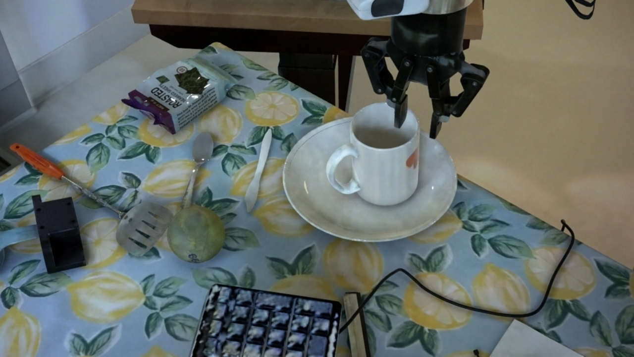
### What distance separates point x=273, y=16 from the camera? Give it in mm. Number only.
1276

### Range to the white mug at pixel x=396, y=179? Give it in mm. Number only.
887

### Straight-line distance, the green fruit at pixel x=201, y=239 to the spatula at pixel x=123, y=239? Give it in mm. Number only.
121

### Find the distance between the spatula at pixel x=123, y=239 and the camera. Give it in mm. Number only.
895

